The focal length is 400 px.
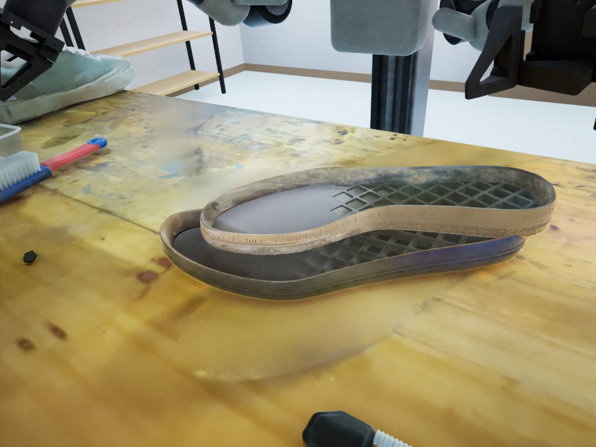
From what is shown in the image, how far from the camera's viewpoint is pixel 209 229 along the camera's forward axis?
28.5cm

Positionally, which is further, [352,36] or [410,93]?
[410,93]

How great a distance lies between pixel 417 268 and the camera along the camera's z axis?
0.277 m

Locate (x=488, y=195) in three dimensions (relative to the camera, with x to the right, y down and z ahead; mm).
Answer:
(144, -21, 306)

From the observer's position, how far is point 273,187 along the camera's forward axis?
34.3 cm

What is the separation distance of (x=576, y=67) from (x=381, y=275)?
231mm

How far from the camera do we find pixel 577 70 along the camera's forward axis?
0.316 m

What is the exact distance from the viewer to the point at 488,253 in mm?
277

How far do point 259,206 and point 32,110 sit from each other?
21.59 inches

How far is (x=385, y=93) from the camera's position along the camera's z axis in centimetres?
89.5

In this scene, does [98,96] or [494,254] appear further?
[98,96]

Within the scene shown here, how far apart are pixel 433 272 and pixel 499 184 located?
98 millimetres

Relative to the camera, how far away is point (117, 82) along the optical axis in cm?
75.8

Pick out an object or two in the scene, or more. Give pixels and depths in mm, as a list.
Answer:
- brown rubber sole [318, 211]: 312 mm
- red blue scrub brush [21, 168]: 436 mm

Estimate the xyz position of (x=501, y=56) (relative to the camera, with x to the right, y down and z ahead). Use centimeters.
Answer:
(17.0, -13.9, 33.8)

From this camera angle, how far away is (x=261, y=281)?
265mm

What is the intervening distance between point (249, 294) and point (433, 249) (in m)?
0.127

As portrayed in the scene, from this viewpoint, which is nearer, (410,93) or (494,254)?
(494,254)
